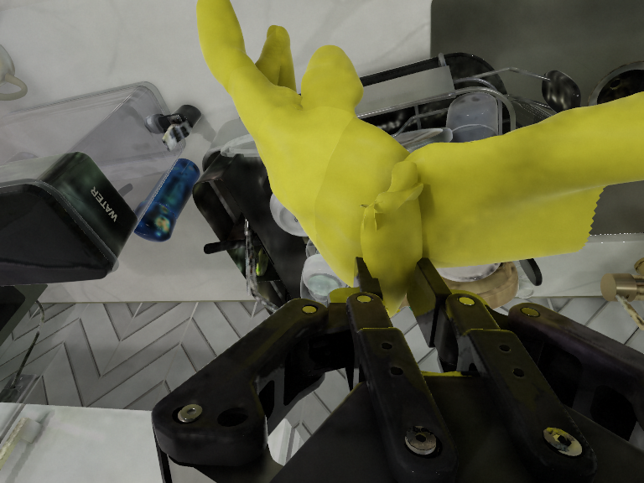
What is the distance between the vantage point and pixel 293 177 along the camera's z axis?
0.15m

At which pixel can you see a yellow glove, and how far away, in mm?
[345,203], 142 mm

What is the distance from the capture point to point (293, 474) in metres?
0.07

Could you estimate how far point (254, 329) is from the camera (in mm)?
108

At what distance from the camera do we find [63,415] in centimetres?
39.3

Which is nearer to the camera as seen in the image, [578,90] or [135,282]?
[578,90]

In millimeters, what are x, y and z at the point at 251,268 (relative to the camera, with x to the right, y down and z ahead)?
(-80, 31, 438)

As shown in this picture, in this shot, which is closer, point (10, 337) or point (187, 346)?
point (187, 346)

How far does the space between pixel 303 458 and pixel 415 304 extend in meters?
0.10

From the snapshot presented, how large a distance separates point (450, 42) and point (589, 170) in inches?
25.67

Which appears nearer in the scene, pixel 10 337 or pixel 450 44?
pixel 450 44

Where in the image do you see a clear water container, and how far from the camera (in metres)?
(74, 147), 0.409 metres

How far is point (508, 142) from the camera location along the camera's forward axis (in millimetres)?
113

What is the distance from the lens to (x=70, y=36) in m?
0.51

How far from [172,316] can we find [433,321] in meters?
0.86

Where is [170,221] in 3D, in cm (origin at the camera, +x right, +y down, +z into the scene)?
(-21.0, -2.7, 53.9)

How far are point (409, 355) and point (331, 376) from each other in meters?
0.66

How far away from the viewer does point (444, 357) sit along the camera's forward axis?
0.425 feet

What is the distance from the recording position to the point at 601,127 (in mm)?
110
